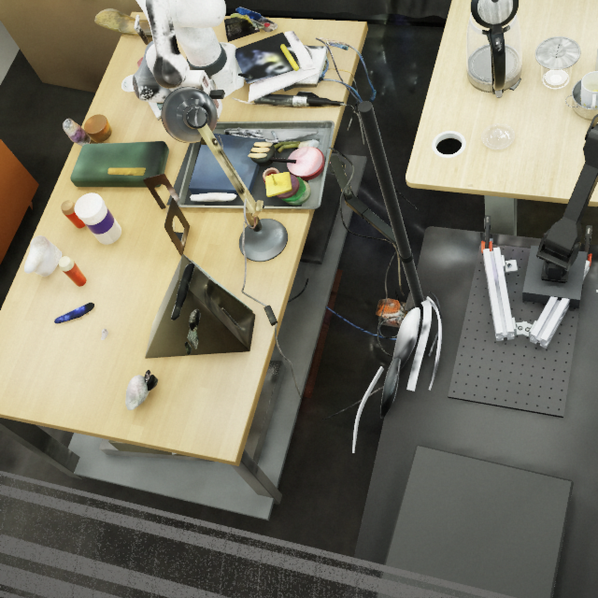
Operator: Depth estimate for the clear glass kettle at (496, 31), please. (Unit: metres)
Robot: roughly 2.28 m
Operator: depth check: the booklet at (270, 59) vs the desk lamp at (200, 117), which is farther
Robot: the booklet
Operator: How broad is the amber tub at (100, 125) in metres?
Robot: roughly 0.08 m
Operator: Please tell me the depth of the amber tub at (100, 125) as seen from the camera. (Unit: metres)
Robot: roughly 2.80 m
